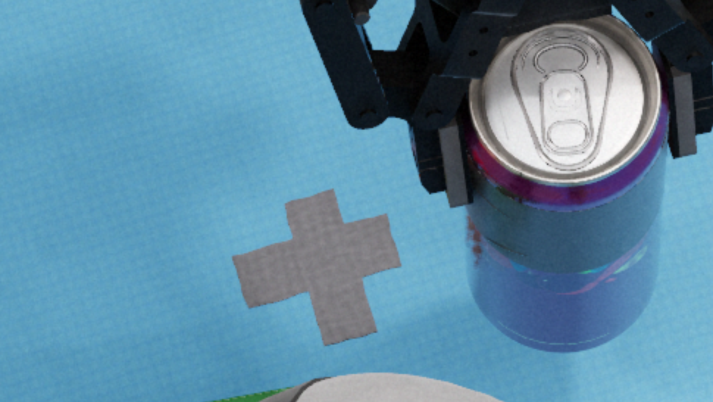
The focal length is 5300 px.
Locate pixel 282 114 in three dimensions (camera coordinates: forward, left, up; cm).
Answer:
(168.8, 2.3, 2.8)

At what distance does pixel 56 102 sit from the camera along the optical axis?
1692 mm

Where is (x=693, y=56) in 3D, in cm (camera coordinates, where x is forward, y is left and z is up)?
(145.6, -9.2, 4.0)

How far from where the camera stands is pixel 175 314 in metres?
1.666

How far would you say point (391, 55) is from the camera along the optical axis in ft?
4.788

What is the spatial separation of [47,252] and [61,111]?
0.157 feet

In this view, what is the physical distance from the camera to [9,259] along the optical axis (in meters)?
1.674

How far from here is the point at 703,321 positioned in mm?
1659

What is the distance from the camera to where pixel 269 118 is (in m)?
1.687

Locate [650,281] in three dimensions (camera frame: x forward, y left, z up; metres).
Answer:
(1.568, -0.087, -0.024)

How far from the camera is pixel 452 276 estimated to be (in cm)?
166.7

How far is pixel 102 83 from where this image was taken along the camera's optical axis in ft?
5.557

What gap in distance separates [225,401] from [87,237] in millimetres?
95

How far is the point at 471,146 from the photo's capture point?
4.811 feet

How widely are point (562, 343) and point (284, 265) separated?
0.130 metres
